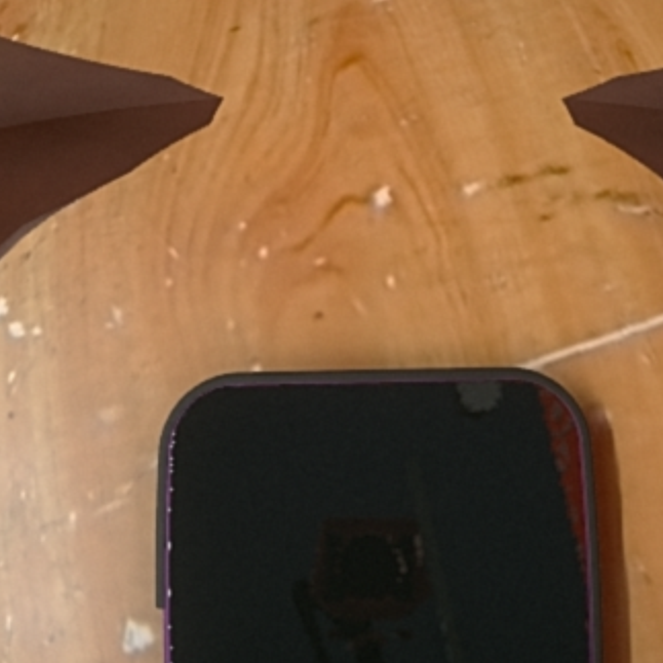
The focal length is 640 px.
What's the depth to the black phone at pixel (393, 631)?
Roughly 9.2 cm.
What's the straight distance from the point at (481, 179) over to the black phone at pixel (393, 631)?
Roughly 9.2 cm.
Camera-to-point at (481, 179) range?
Roughly 13.2 cm.
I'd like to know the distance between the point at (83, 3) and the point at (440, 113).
Roughly 11.9 cm.
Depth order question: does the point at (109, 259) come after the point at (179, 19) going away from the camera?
No.
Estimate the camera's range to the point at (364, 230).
Roughly 13.1 cm.
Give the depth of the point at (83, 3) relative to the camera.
Roughly 17.1 cm.
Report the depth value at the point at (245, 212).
Roughly 13.6 cm.
